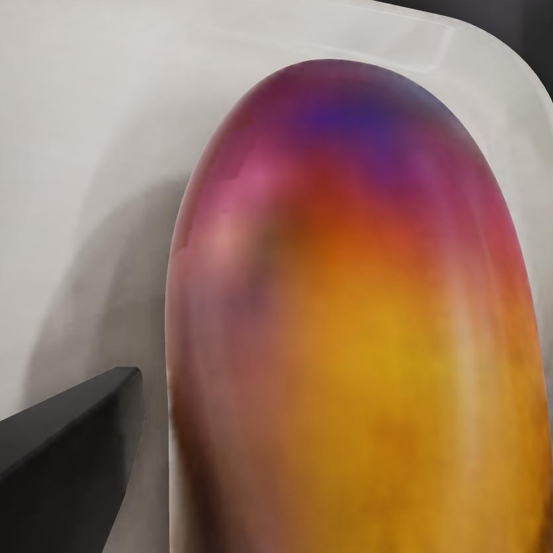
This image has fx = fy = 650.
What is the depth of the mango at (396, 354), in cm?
9.5
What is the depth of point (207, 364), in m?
0.089
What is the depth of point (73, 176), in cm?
14.6
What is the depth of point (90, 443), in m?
0.087
